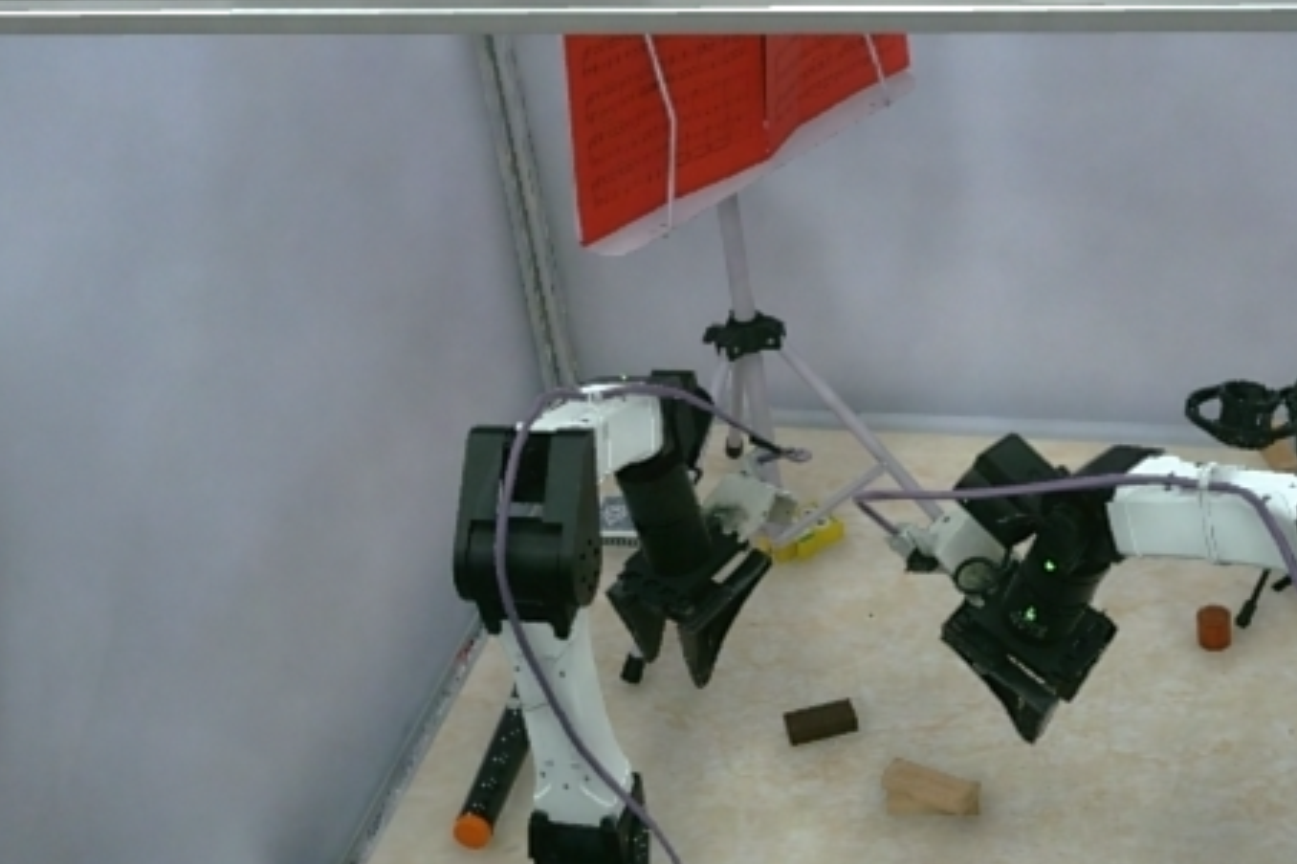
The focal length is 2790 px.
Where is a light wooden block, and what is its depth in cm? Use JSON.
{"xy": [962, 796], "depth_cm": 224.8}
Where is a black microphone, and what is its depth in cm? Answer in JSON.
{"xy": [506, 747], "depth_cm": 237.5}
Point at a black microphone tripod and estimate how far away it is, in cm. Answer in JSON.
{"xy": [1238, 394], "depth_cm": 235.3}
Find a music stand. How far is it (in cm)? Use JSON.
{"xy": [744, 334], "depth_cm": 243.4}
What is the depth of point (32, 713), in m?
1.957
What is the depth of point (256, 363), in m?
2.258
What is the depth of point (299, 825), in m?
2.366
